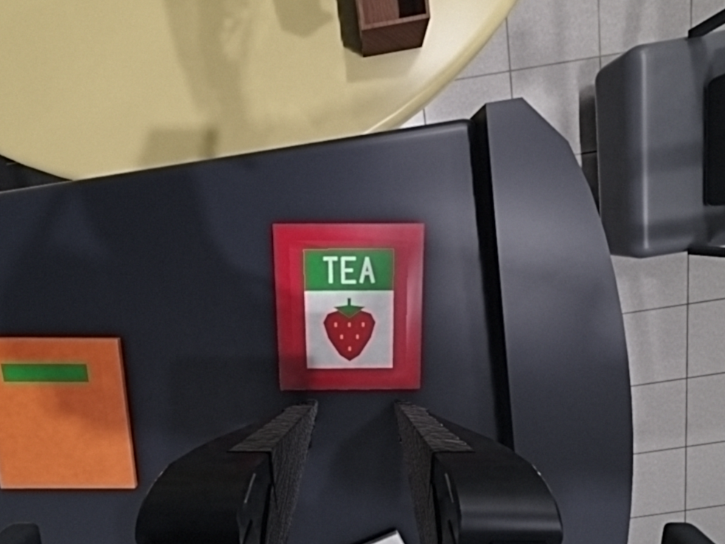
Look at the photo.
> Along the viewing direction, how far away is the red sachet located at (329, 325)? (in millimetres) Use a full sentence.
The picture puts the red sachet located at (329, 325) at a depth of 135 mm.
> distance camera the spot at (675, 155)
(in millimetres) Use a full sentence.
As far as I can tell, the spot at (675, 155) is 880 mm from the camera.
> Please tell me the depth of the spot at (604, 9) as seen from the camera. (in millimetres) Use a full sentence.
The spot at (604, 9) appears at a camera distance of 1027 mm.
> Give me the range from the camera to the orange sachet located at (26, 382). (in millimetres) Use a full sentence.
The orange sachet located at (26, 382) has a depth from the camera of 136 mm.
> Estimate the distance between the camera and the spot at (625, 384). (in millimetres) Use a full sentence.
In this image, the depth of the spot at (625, 384) is roughly 137 mm.
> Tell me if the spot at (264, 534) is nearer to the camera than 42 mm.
no
